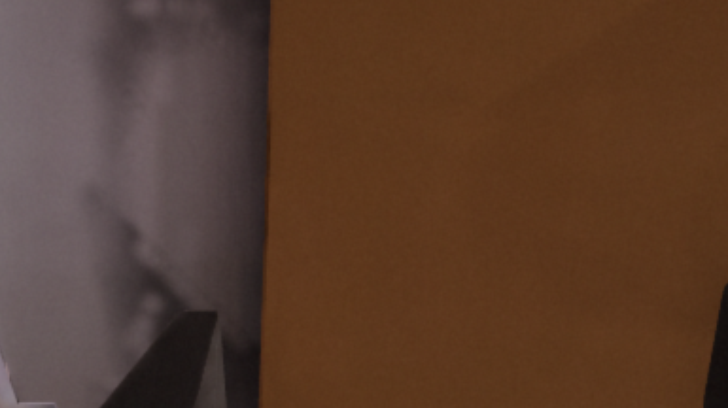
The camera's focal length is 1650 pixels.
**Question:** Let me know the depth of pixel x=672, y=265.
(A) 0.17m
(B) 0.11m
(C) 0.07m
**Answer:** A

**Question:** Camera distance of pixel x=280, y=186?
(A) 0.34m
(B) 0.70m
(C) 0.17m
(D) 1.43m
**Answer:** C

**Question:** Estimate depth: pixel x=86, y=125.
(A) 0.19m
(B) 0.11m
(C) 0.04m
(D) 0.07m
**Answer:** A

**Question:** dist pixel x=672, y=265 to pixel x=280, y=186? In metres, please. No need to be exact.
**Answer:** 0.04m

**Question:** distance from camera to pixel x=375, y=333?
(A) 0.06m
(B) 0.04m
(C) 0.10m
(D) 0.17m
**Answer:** D

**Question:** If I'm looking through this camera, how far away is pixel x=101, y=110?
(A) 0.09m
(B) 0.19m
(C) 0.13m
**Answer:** B

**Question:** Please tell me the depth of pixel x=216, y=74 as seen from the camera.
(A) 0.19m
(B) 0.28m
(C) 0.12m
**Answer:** A

